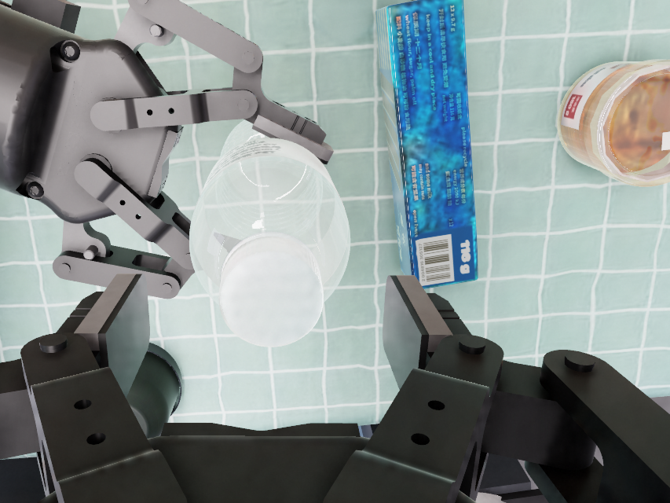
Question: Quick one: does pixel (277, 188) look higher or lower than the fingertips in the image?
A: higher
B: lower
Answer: A

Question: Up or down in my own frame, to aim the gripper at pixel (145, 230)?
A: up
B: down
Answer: B

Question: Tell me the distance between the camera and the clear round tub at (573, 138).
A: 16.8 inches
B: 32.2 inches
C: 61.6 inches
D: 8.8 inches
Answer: A

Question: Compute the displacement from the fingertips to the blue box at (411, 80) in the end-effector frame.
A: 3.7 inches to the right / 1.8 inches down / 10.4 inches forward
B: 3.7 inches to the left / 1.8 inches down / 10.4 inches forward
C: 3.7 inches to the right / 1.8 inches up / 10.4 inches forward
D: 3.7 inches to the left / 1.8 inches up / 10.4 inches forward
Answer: C

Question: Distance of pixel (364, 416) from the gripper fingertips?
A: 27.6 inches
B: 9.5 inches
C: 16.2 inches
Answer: C

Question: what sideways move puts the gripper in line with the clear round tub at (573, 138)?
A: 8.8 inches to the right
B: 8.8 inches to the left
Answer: A

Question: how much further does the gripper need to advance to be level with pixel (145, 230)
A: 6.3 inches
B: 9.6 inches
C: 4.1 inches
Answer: C

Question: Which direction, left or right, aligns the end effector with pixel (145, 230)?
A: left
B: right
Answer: A

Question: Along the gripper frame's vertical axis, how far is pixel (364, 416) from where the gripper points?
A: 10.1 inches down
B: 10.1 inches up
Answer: A

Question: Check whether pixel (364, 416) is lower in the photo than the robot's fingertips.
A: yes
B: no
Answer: A

